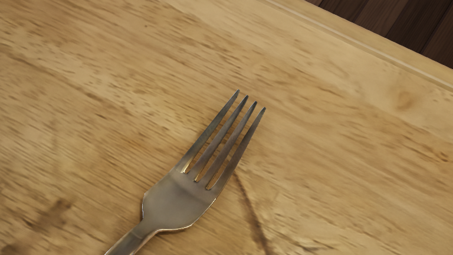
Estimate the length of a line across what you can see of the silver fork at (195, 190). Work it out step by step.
True size ≈ 2.6 cm
Endpoints: (171, 169), (211, 205)
Size in pixels = √((211 - 171)² + (205 - 169)²) = 54 px
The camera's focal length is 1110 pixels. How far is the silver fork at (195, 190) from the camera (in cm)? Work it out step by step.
Distance = focal length × true size / size in pixels = 1110 × 2.6 / 54 = 53.4 cm
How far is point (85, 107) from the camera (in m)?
0.54
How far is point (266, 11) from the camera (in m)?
0.57
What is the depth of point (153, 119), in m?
0.54
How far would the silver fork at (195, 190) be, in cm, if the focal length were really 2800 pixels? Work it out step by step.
Distance = focal length × true size / size in pixels = 2800 × 2.6 / 54 = 134.8 cm
